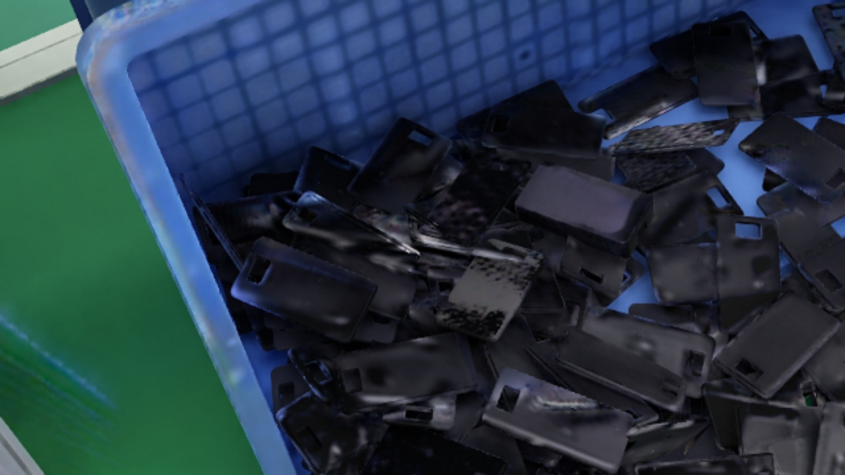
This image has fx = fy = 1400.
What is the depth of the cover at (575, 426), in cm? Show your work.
Actual span ≈ 6.7 cm
Opposite edges: (492, 394), (625, 446)
Span in pixels = √((625 − 492)² + (446 − 394)²) = 143 px
Distance = focal length × actual span ÷ span in pixels = 1400 × 6.7 ÷ 143 = 65.6 cm
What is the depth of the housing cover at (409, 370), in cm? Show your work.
Actual span ≈ 6.8 cm
Opposite edges: (336, 385), (472, 359)
Span in pixels = √((472 − 336)² + (385 − 359)²) = 138 px
Distance = focal length × actual span ÷ span in pixels = 1400 × 6.8 ÷ 138 = 69.0 cm
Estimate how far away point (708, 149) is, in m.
0.813
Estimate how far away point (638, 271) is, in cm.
76.0
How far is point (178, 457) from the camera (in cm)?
77.0
